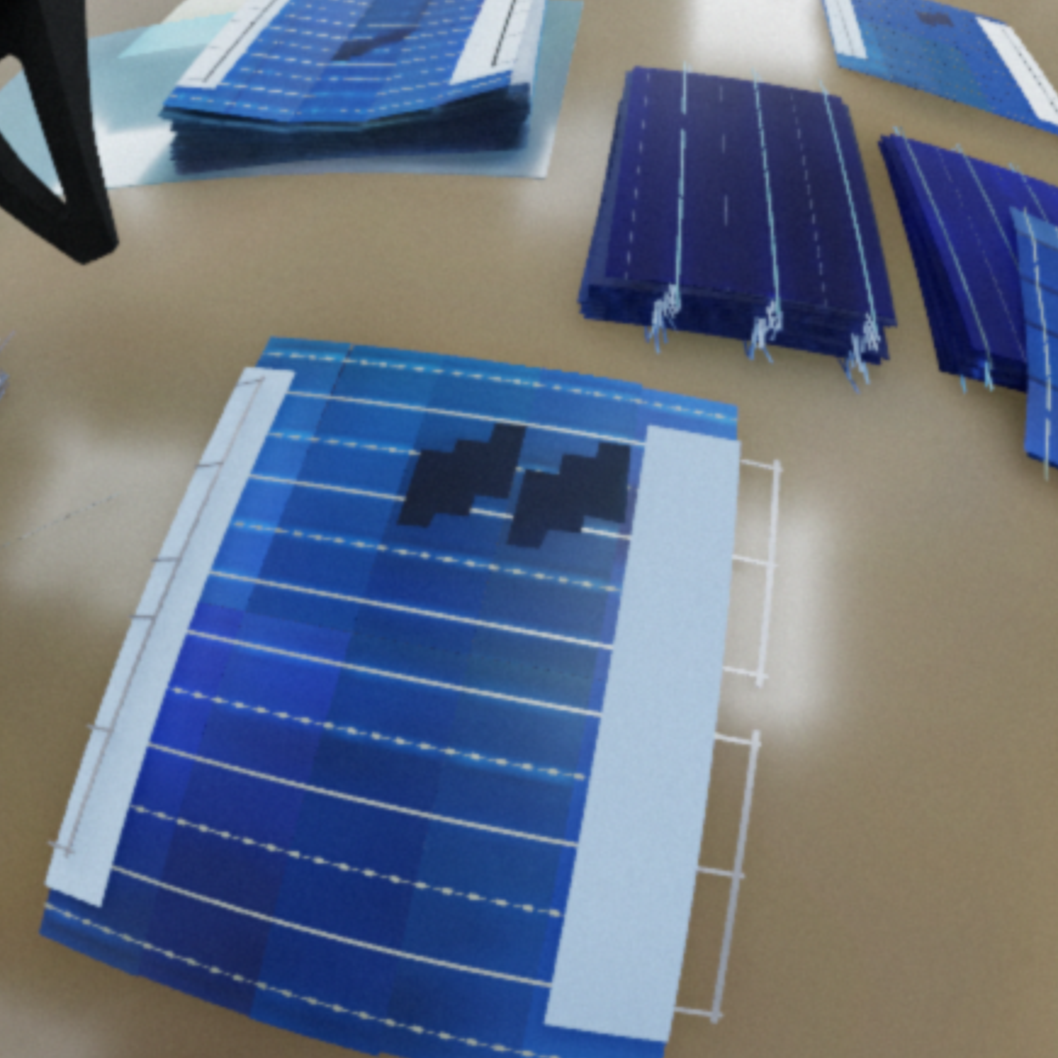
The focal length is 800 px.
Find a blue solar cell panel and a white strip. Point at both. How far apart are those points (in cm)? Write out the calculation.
Blue solar cell panel: at (441, 791), depth ≈ 20.3 cm
White strip: at (653, 803), depth ≈ 20.1 cm
Offset across the image ≈ 5.4 cm
Depth offset = 20.3 − 20.1 = 0.2 cm
Straight-line distance = √(offset across the image² + depth offset²) = √(5.4² + 0.2²) = 5.4 cm
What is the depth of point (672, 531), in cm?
23.5
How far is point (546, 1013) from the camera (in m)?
0.18
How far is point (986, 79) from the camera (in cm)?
39.3
